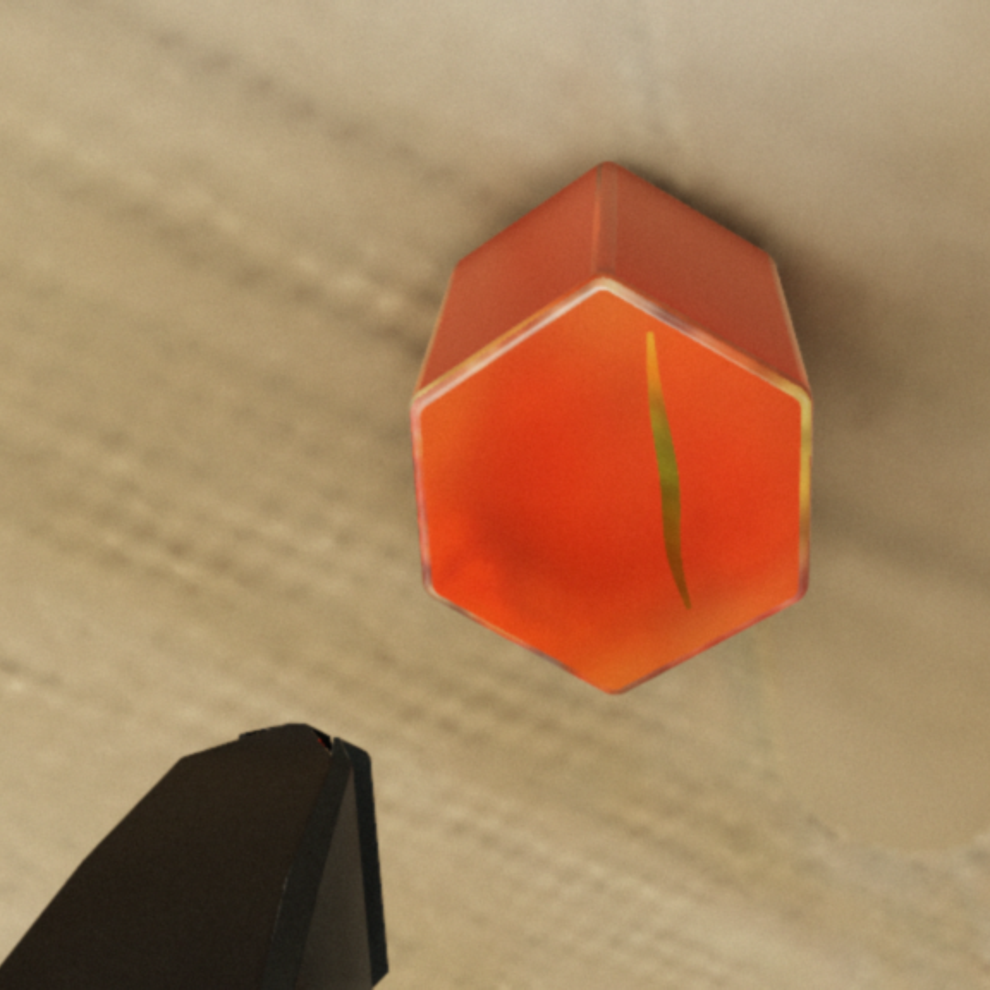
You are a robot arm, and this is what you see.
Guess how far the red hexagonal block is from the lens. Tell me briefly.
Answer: About 139 mm.
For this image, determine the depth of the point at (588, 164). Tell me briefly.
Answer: 175 mm, roughly.
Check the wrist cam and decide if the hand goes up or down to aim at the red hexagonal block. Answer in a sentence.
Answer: The gripper should go up.
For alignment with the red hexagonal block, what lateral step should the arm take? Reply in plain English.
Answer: Roughly 4 mm to the left for the red hexagonal block.
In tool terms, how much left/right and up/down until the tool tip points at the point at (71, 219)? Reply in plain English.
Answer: 69 mm to the left and 22 mm up, then it's aligned.
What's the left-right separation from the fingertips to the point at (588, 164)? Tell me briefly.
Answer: About 11 mm to the left.
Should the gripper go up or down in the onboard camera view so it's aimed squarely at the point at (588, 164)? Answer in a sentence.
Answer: Move up in the image.
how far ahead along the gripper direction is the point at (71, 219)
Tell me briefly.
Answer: 85 mm.
